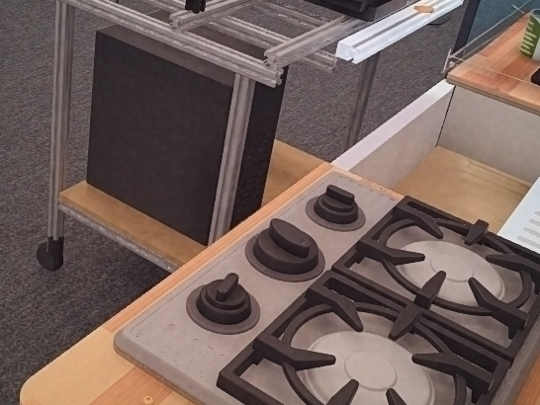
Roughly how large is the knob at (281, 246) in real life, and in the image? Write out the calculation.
True size ≈ 4.7 cm
Edges: (258, 235), (317, 264)
Size in pixels = √((317 − 258)² + (264 − 235)²) = 66 px
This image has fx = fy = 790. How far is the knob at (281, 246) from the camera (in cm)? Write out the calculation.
Distance from the camera = focal length × true size / size in pixels = 790 × 4.7 / 66 = 56.3 cm
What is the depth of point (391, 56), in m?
2.48
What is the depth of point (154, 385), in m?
0.46
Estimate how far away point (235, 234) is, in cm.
60.4
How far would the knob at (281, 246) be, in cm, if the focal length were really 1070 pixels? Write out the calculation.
Distance from the camera = focal length × true size / size in pixels = 1070 × 4.7 / 66 = 76.2 cm
